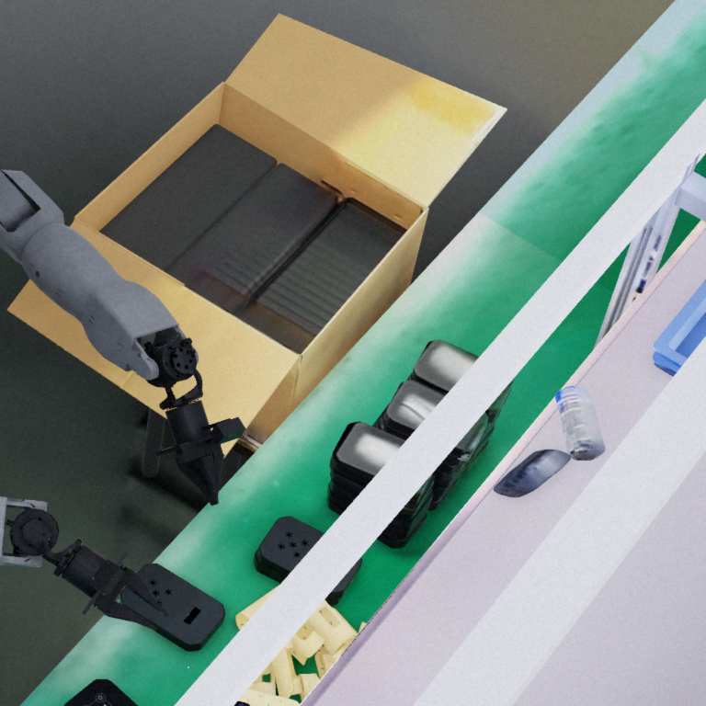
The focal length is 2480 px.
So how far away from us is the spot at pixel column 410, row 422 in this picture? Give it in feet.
12.3 feet.

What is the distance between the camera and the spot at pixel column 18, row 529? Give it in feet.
11.4 feet.

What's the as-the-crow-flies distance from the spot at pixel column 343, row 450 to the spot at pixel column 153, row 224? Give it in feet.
2.0 feet.

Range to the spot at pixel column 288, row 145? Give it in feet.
13.9 feet.

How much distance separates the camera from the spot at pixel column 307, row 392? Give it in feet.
13.2 feet.

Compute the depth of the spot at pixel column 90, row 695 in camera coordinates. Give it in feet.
11.6 feet.

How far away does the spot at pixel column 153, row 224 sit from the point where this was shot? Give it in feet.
13.5 feet.

